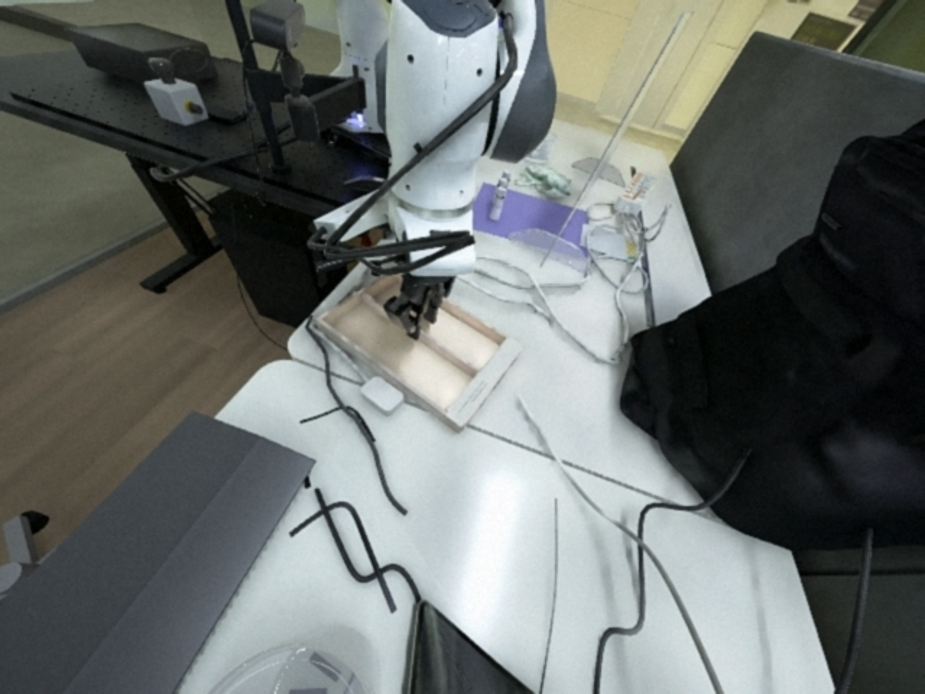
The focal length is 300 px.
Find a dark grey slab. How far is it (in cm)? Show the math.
Position in the image: (187, 500)
Opposite edges: (78, 527), (220, 615)
Span in pixels = √((220 − 78)² + (615 − 527)²) = 167 px
Physical span ≈ 14.7 cm
Depth = focal length × physical span / span in pixels = 300 × 14.7 / 167 = 26.4 cm
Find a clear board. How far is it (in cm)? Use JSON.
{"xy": [542, 239], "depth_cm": 68.6}
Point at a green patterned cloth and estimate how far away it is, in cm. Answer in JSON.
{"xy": [536, 175], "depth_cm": 92.4}
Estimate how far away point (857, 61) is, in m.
0.61
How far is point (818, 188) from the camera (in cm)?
59.9
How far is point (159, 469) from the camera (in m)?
0.29
